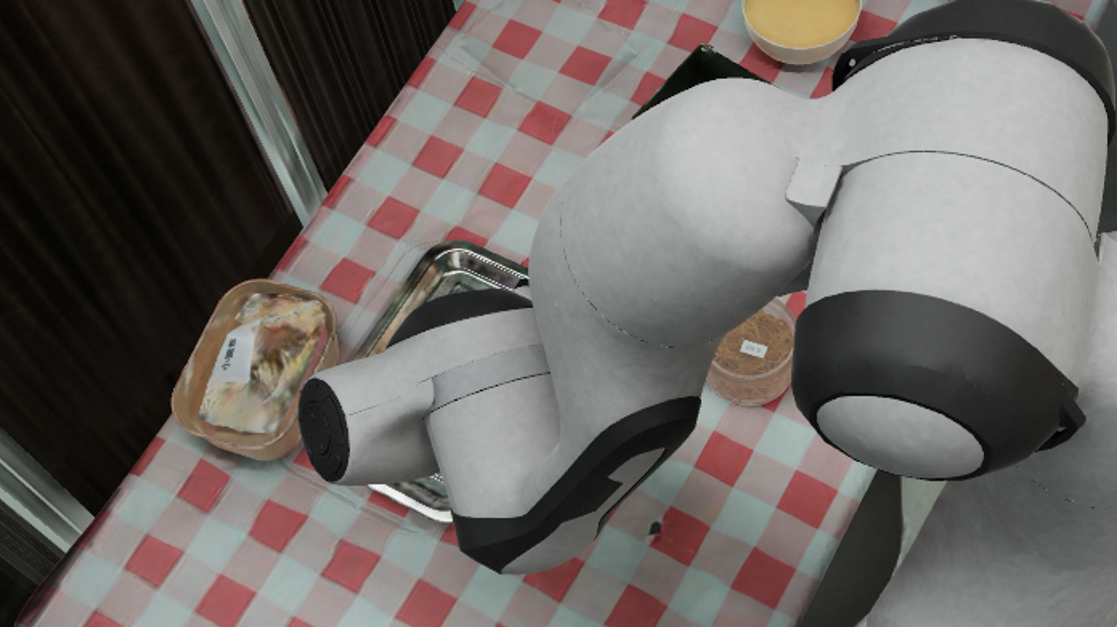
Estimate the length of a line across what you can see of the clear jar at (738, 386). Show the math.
Physical span ≈ 6.8 cm
Edges: (711, 388), (787, 385)
Span in pixels = sqrt((787 - 711)^2 + (388 - 385)^2) = 76 px
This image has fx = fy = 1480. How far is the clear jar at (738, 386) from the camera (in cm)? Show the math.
Depth = focal length * physical span / span in pixels = 1480 * 6.8 / 76 = 132.4 cm
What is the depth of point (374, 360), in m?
0.948
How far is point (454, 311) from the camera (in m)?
0.920
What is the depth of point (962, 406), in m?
0.554
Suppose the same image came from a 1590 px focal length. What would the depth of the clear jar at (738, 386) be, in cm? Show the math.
Depth = focal length * physical span / span in pixels = 1590 * 6.8 / 76 = 142.3 cm
